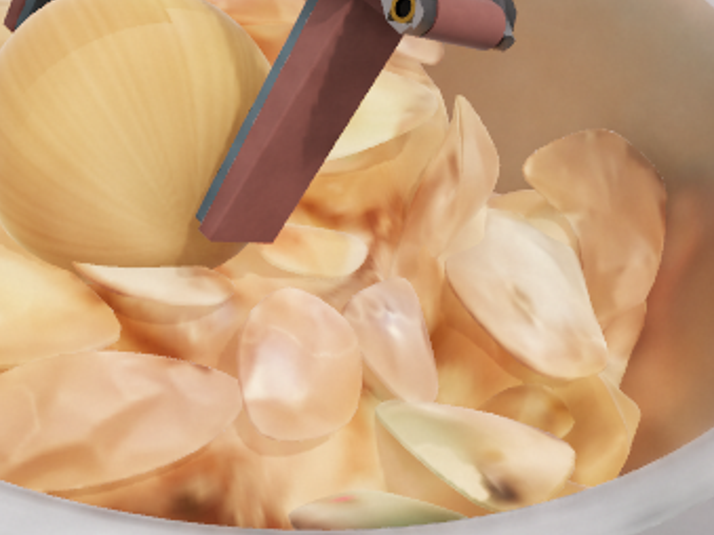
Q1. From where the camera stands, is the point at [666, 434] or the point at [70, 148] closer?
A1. the point at [70, 148]

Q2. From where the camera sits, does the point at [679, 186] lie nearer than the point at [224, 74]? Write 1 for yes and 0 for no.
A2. 0

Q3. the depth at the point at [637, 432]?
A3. around 407 millimetres

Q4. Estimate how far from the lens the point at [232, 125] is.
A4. around 328 millimetres

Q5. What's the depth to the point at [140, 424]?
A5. around 308 millimetres

